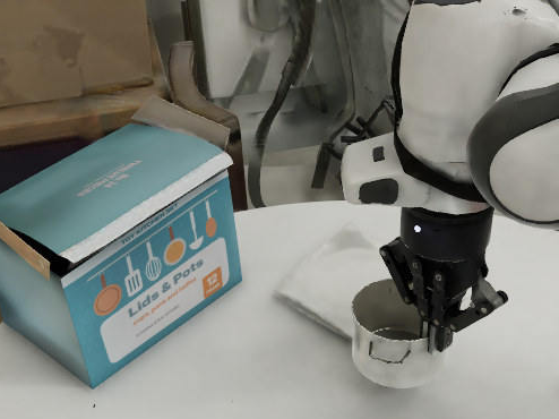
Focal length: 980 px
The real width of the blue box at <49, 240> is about 30cm.
